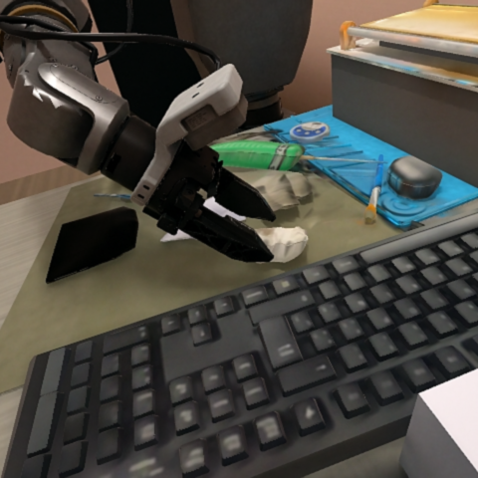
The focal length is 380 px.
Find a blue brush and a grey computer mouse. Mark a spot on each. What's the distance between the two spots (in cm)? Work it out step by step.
Blue brush: pixel (370, 211), depth ≈ 34.2 cm
Grey computer mouse: pixel (412, 183), depth ≈ 35.3 cm
Gap in the image plane ≈ 5.0 cm
Depth gap = 35.3 − 34.2 = 1.1 cm
Total distance = √(gap in the image plane² + depth gap²) = √(5.0² + 1.1²) = 5.1 cm
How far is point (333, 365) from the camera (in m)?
0.219
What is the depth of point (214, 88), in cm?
22.2
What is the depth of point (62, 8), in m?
0.320
